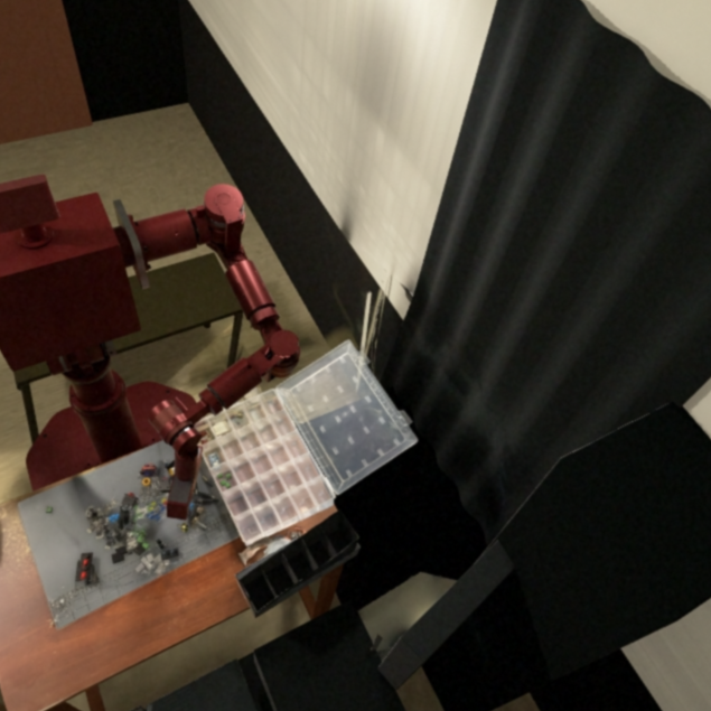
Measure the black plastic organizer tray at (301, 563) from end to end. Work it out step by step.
Physical size: about 27.9 cm
Edge pixels: (244, 596), (353, 528)
Size in the image = sqrt((353 - 244)^2 + (596 - 528)^2) = 128 px
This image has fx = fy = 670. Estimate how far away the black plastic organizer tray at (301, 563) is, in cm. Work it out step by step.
Depth = focal length * physical size / size in the image = 670 * 27.9 / 128 = 146.0 cm
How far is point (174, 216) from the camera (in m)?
1.48
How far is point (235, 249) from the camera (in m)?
1.57
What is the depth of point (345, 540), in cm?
161.1
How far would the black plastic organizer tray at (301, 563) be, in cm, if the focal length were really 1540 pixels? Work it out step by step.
Depth = focal length * physical size / size in the image = 1540 * 27.9 / 128 = 335.7 cm
